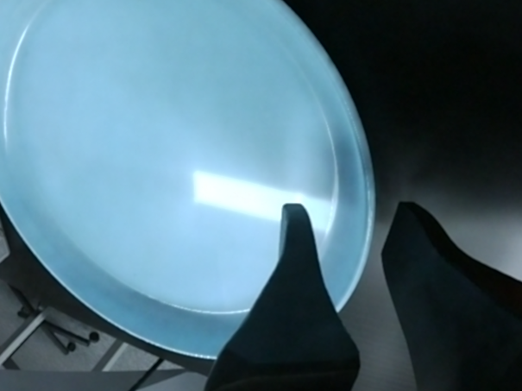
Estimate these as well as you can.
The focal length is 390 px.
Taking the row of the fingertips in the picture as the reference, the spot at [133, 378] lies below it.
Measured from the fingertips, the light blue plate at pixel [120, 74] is 3.7 inches away.
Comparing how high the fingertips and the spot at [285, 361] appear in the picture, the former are higher.
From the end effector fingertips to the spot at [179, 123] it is 2.6 inches.
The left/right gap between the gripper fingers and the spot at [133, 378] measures 4.8 inches to the left.
